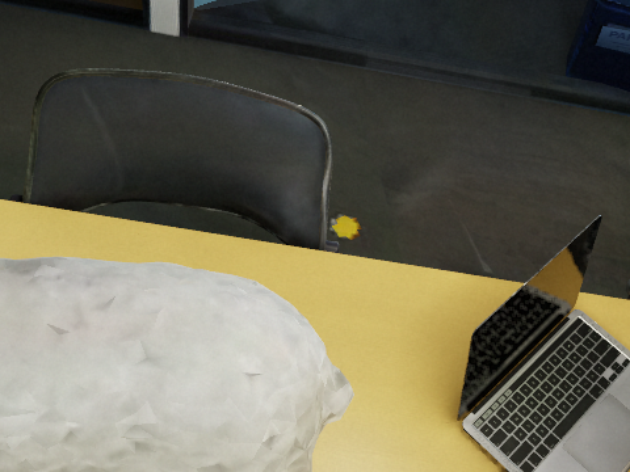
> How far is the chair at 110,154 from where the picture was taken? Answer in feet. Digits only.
4.6
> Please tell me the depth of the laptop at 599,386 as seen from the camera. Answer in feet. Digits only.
4.2
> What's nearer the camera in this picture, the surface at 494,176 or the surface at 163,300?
surface at 163,300
